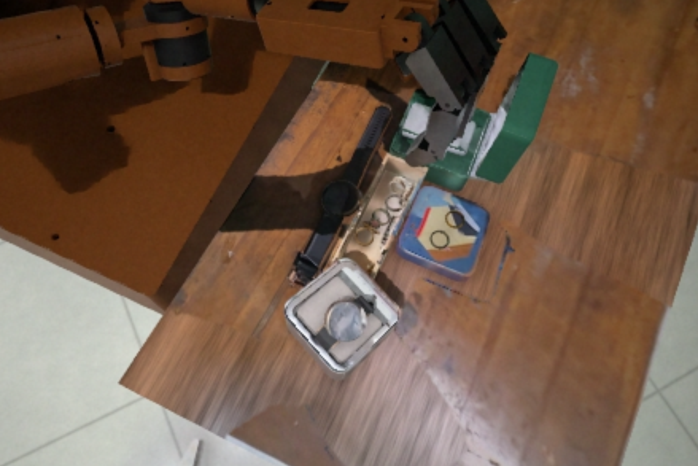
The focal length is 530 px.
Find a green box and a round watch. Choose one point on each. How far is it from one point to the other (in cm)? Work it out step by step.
Green box: pixel (495, 163), depth ≈ 55.9 cm
Round watch: pixel (350, 314), depth ≈ 51.5 cm
Offset in the image plane ≈ 21.5 cm
Depth offset = 55.9 - 51.5 = 4.4 cm
Straight-line distance = sqrt(offset in the image plane^2 + depth offset^2) = sqrt(21.5^2 + 4.4^2) = 21.9 cm
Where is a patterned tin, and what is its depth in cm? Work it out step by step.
Location: (412, 242)
Edges: (407, 216), (481, 248)
Apparent size = sqrt((481 - 407)^2 + (248 - 216)^2) = 81 px
Real size ≈ 8.9 cm
Distance = focal length * real size / apparent size = 530 * 8.9 / 81 = 58.2 cm
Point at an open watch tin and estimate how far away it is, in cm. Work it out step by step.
Location: (372, 296)
Edges: (306, 349), (376, 283)
Apparent size = sqrt((376 - 306)^2 + (349 - 283)^2) = 96 px
Real size ≈ 9.6 cm
Distance = focal length * real size / apparent size = 530 * 9.6 / 96 = 53.0 cm
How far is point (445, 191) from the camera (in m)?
0.62
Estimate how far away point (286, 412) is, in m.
0.55
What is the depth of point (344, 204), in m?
0.62
